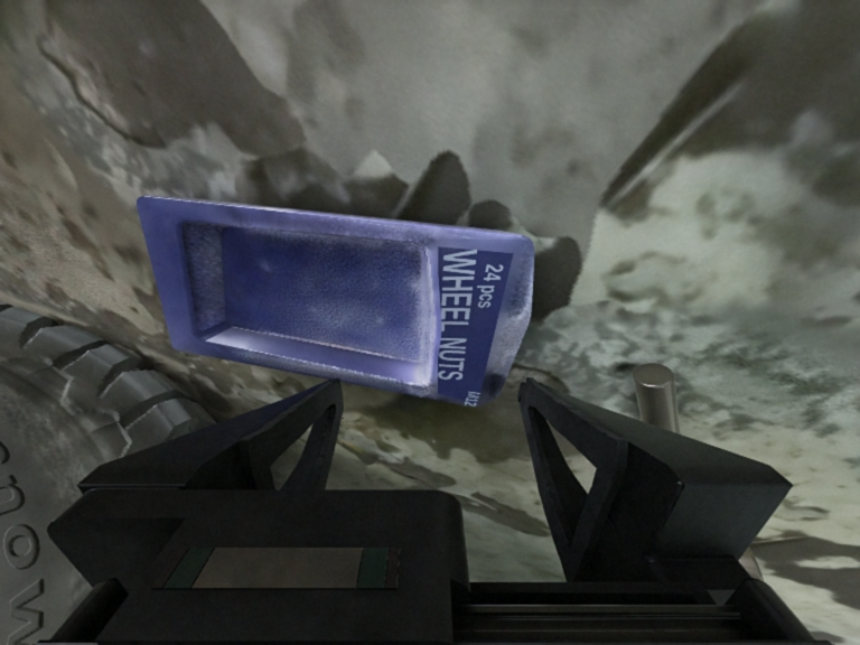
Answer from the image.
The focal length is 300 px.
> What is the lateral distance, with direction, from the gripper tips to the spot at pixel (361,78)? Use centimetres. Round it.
Left by 3 cm
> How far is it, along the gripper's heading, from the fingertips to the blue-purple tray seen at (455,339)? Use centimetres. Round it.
Roughly 5 cm
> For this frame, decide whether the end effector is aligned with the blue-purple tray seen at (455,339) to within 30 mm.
Yes
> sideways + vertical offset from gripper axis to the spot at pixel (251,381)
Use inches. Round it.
Left by 8 in / down by 4 in
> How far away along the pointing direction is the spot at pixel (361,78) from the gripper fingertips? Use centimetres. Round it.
Roughly 6 cm
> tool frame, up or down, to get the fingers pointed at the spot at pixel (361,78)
Up
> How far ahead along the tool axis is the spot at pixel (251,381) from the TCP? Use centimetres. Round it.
Roughly 15 cm
